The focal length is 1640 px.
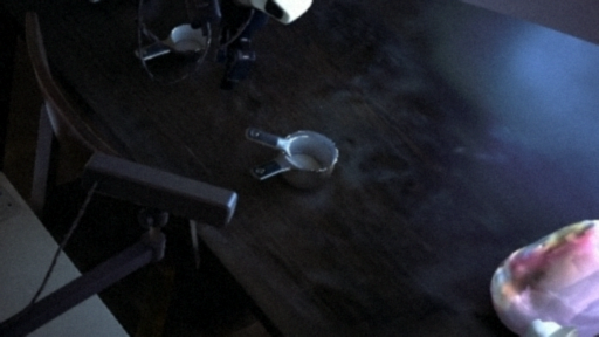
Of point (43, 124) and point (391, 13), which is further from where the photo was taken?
point (391, 13)

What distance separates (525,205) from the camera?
2.569m

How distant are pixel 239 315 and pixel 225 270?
331 millimetres

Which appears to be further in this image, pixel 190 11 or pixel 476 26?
pixel 476 26

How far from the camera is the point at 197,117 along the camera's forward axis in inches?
101.99

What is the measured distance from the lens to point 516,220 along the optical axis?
2.542 meters

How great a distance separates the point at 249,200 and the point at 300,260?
0.439 ft

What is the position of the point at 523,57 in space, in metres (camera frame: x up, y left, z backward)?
(0.190, -0.385, -2.820)

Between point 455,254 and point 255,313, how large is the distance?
1.083ft

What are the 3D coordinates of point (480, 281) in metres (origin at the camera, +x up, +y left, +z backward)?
(-0.168, -0.269, -2.441)

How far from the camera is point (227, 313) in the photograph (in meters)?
2.697

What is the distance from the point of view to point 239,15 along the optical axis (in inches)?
94.64

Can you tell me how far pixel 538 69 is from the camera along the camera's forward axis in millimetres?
2805

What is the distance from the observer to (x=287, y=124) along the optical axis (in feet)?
8.569

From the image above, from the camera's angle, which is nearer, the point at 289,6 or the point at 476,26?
the point at 289,6

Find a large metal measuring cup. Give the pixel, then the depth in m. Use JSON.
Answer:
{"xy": [316, 178], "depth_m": 2.499}

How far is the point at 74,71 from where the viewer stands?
2.619 metres

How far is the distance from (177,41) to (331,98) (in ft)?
0.899
